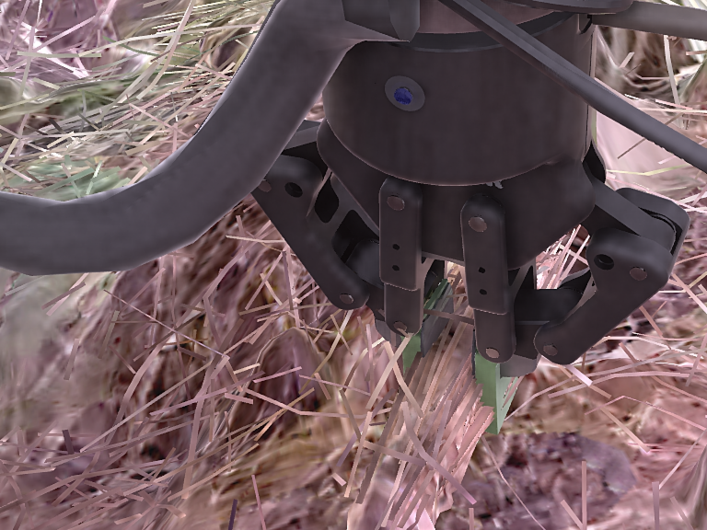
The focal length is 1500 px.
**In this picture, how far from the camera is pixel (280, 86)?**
368 mm

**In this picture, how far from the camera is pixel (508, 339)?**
459 mm

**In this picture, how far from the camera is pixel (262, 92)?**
369 mm

